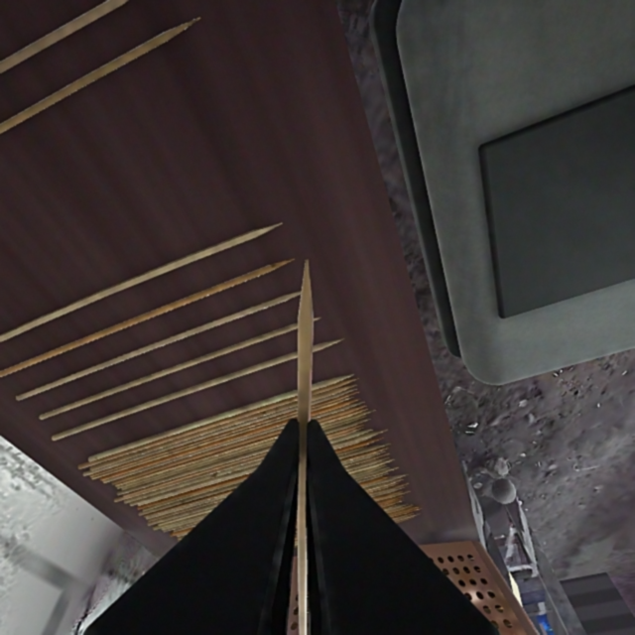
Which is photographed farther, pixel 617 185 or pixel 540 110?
pixel 617 185

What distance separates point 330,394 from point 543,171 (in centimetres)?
28.5

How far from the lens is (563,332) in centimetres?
44.1

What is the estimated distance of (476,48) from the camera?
28.6cm

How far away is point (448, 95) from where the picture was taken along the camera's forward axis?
30.7cm

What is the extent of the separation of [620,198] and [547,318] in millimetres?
144

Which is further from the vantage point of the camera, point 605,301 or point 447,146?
point 605,301

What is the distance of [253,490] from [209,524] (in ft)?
0.038

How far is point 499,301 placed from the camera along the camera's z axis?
16.04 inches

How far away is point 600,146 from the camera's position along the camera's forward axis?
1.054 ft

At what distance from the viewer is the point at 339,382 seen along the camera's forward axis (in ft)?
0.825

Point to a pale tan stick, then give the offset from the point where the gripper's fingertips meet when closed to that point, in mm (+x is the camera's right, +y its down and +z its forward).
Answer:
(26, 53), offset (-115, -146, 33)

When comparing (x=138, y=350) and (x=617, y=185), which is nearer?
(x=138, y=350)

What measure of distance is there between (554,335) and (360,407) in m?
0.318

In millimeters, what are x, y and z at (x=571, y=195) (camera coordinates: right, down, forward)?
(243, -117, 344)

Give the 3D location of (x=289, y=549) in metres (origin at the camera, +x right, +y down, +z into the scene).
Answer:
(-0.007, 0.058, 0.089)

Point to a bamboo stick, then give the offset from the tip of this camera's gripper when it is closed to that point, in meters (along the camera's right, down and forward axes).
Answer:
(176,395), offset (-0.094, 0.017, 0.137)

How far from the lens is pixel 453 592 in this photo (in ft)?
0.149

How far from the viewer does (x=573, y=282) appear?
39.5cm
